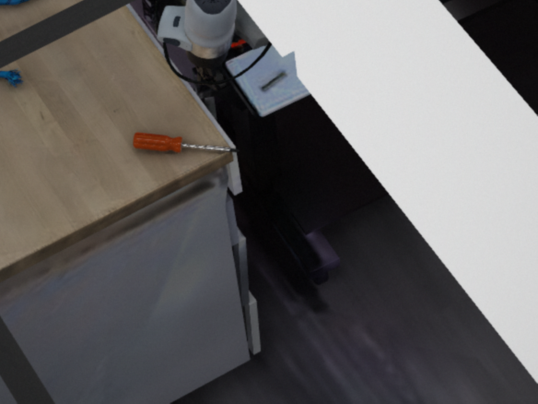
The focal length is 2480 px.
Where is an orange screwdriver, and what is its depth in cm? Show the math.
Location: (174, 143)
Endpoints: (133, 139), (237, 151)
Apparent size = √((237 - 133)² + (151 - 139)²) = 105 px
Physical size ≈ 18.6 cm
Distance from the camera = focal length · physical size / apparent size = 2480 · 18.6 / 105 = 439.3 cm
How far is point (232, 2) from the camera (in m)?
4.19
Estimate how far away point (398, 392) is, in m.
5.09
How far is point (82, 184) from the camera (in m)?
4.43
